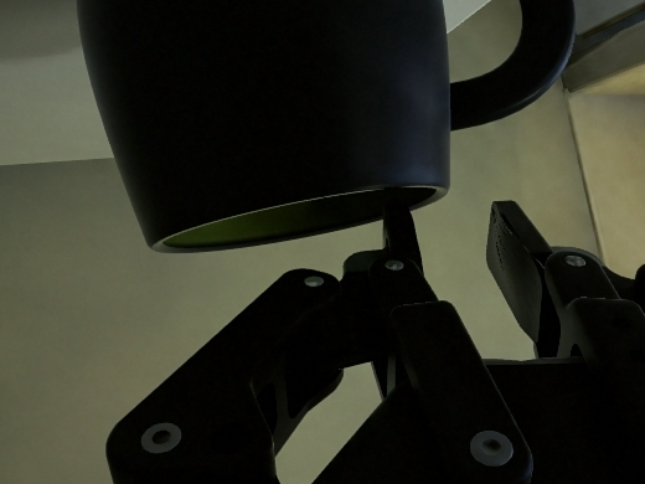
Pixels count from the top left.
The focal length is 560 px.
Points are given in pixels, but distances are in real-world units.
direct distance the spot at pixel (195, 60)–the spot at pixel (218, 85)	0.3 inches
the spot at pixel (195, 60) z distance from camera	4.8 inches
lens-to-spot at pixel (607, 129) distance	38.8 inches
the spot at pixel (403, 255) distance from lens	5.3 inches
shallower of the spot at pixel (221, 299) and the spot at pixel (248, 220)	the spot at pixel (248, 220)
